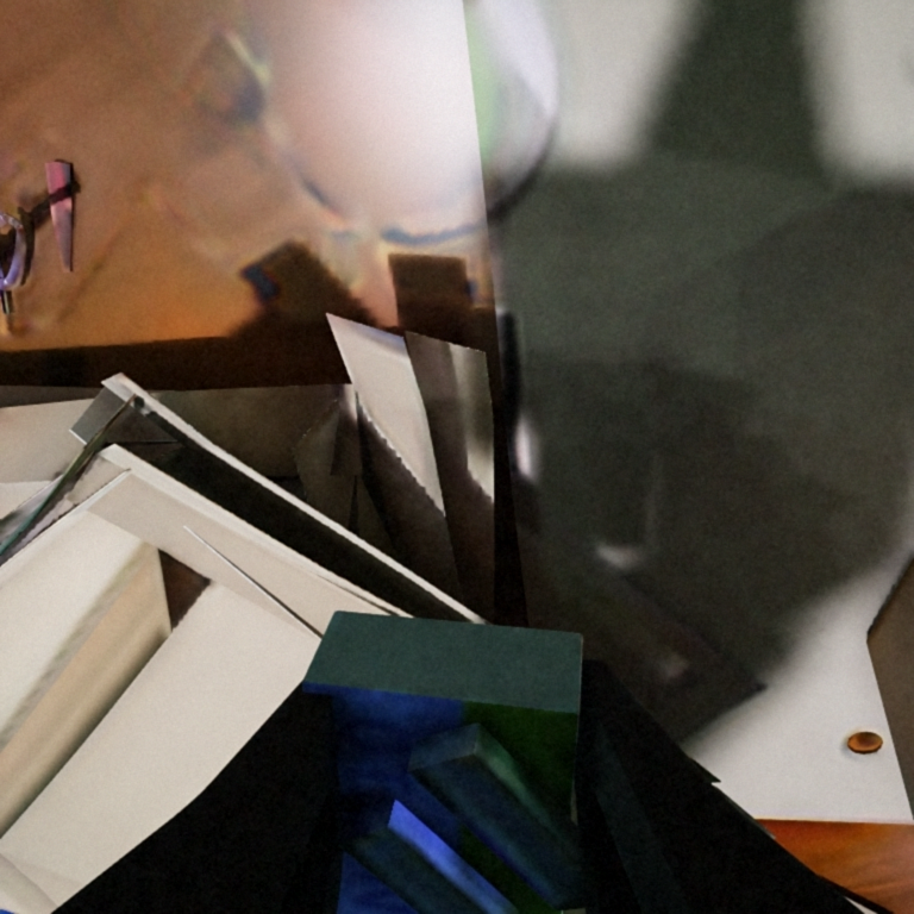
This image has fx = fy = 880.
(1) Robot, how far forward along the approach axis is the purple plastic string at pixel 11,277 from your fingertips in inches? No need to be exact. Answer in JSON.
Solution: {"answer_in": 6}
(2) The purple plastic string at pixel 11,277: lateral and vertical shift needed to align the TCP in inches? No need to be exact. Answer in JSON. Positive means right and up.
Solution: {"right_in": -5, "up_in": 0}
